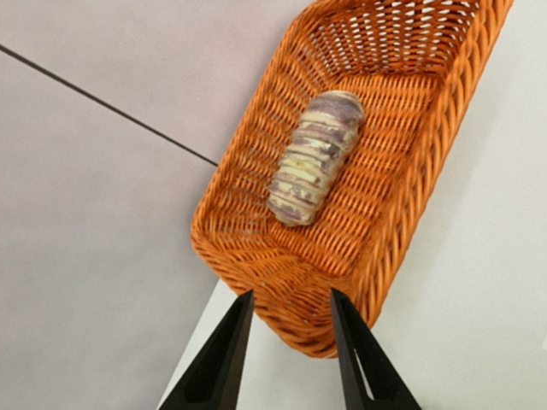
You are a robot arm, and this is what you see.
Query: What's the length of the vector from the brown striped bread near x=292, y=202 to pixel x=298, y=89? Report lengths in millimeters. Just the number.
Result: 140
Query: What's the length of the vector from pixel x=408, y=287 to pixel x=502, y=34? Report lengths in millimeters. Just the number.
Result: 248
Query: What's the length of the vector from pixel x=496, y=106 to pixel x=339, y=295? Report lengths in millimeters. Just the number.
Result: 219
